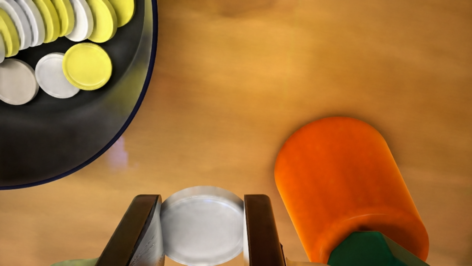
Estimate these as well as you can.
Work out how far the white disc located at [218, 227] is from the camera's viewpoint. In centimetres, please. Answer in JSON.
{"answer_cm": 10}
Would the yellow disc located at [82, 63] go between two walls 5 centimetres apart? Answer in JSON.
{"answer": true}
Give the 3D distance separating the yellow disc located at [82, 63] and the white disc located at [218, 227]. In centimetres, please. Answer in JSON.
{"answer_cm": 15}
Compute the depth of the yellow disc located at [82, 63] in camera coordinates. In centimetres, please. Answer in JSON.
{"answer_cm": 22}
